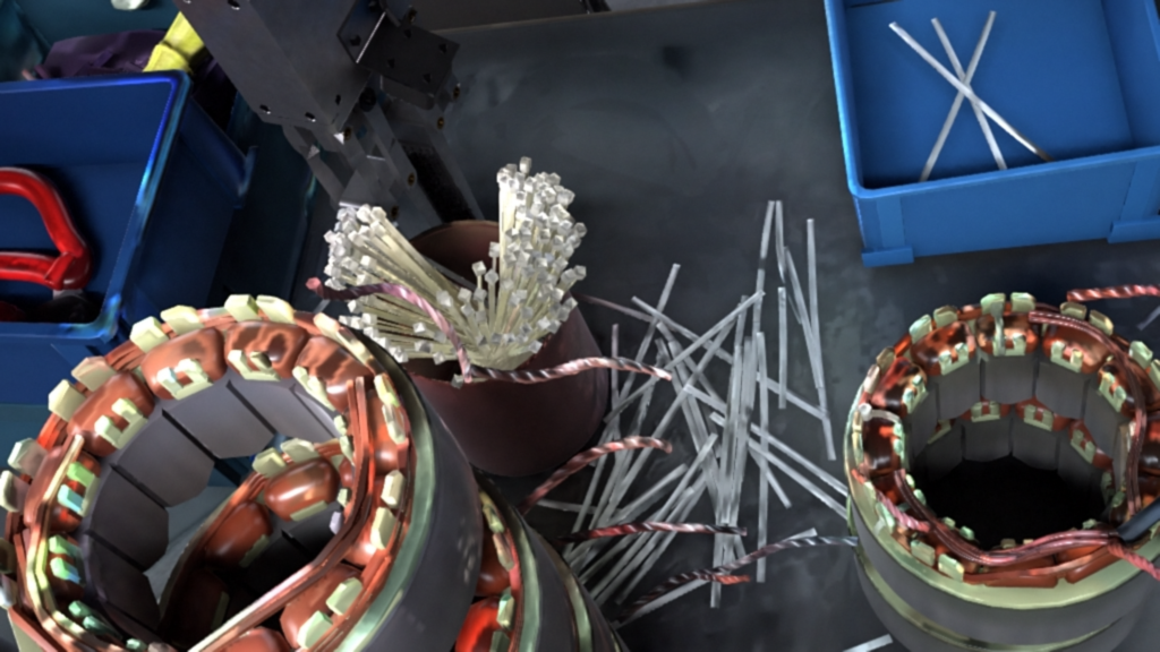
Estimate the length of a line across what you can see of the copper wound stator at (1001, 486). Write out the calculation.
Real span: about 12.6 cm
Edge pixels: (1001, 293), (1001, 644)
Apparent span = 644 - 293 = 351 px
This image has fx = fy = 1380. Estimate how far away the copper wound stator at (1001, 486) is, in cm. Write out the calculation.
Distance = focal length * real span / apparent span = 1380 * 12.6 / 351 = 49.5 cm
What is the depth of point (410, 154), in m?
0.662
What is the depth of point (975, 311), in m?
0.514
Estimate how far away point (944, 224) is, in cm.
62.9
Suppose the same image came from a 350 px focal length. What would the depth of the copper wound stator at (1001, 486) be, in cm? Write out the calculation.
Distance = focal length * real span / apparent span = 350 * 12.6 / 351 = 12.6 cm
